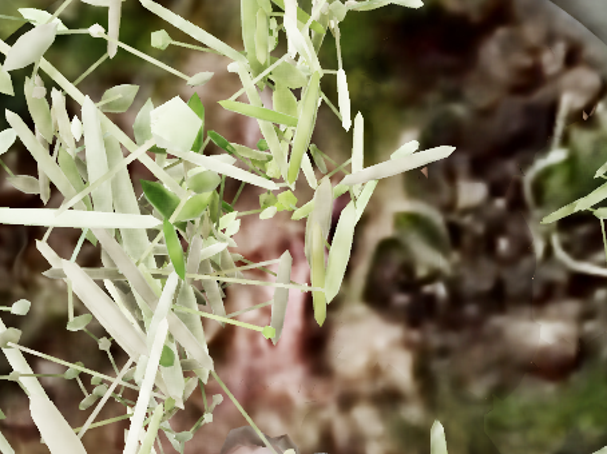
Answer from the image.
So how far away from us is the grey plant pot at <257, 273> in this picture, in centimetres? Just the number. 13.1
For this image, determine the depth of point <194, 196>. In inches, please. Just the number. 2.5
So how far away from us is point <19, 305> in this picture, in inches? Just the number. 3.6
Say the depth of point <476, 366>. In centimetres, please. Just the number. 13.9
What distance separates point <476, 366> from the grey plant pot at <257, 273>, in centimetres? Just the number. 5.0
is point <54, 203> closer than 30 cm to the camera yes
